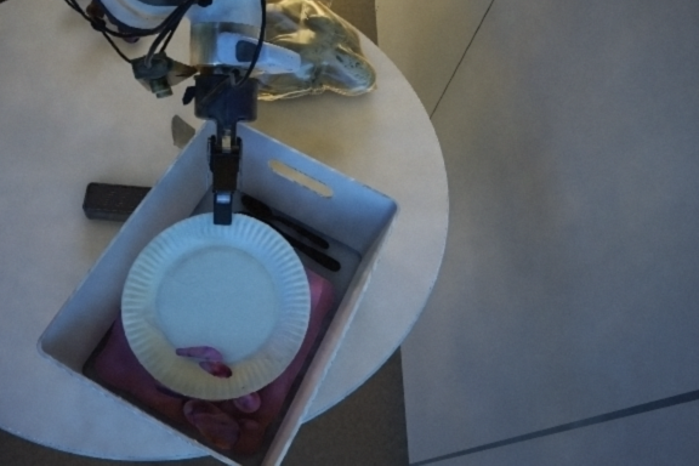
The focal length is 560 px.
1. How much is the width of the white plate at (249, 285)?
About 0.223m.
2. what depth is the white plate at (249, 285) at
About 0.699m.
3. Roughly how far is the black plastic spoon at (249, 202) from the white plate at (249, 285) in the actual scene?
About 0.223m.
4. Depth estimate for the black plastic spoon at (249, 202), please.
About 0.891m.
